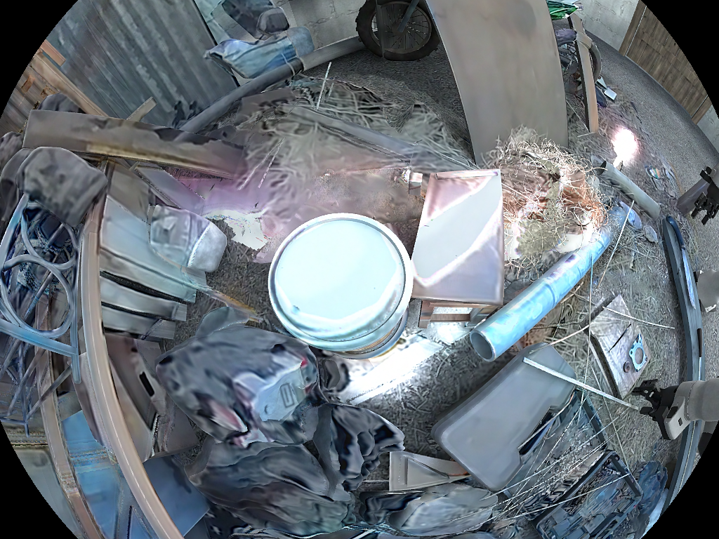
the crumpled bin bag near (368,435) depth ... 18.3 inches
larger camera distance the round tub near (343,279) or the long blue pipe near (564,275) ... the long blue pipe
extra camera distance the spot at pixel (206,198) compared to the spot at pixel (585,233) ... 13.8 inches
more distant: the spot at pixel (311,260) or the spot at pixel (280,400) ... the spot at pixel (280,400)
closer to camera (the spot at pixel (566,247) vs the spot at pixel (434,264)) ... the spot at pixel (434,264)
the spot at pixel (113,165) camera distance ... 18.7 inches
